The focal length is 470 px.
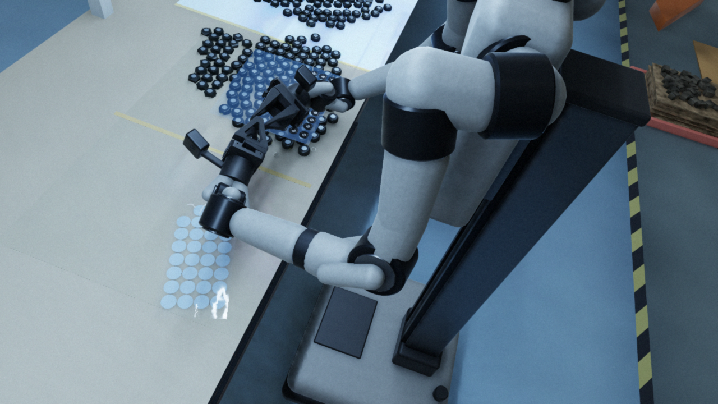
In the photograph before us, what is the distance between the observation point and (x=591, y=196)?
7.463ft

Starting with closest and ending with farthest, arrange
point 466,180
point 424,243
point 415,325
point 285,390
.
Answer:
1. point 466,180
2. point 415,325
3. point 285,390
4. point 424,243

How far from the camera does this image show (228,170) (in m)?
0.863

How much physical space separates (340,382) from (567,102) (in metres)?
1.024

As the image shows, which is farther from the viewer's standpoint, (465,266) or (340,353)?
(340,353)

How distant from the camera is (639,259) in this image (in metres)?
2.087

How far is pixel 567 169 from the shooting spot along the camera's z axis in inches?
28.35

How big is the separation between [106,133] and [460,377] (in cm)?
132.5

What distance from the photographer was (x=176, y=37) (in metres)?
1.316

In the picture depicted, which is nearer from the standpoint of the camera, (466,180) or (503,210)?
(466,180)

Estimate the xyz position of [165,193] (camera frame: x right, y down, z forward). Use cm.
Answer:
(-41.1, -1.7, 100.1)

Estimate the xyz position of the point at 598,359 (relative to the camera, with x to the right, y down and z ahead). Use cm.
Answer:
(89.7, 58.9, 176.2)

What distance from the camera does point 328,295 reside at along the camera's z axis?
1.514 m

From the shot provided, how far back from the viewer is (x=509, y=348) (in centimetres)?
172.9

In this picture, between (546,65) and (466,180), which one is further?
(466,180)

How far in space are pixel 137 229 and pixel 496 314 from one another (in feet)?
4.428

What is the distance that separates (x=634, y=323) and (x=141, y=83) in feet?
6.411

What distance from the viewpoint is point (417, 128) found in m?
0.505

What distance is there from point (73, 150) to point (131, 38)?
416 mm

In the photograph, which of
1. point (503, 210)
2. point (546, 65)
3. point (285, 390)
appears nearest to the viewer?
point (546, 65)

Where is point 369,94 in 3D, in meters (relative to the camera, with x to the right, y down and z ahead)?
(0.024, -0.248, 1.088)

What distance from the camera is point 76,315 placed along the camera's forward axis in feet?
2.698

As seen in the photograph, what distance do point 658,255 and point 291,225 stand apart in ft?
6.639
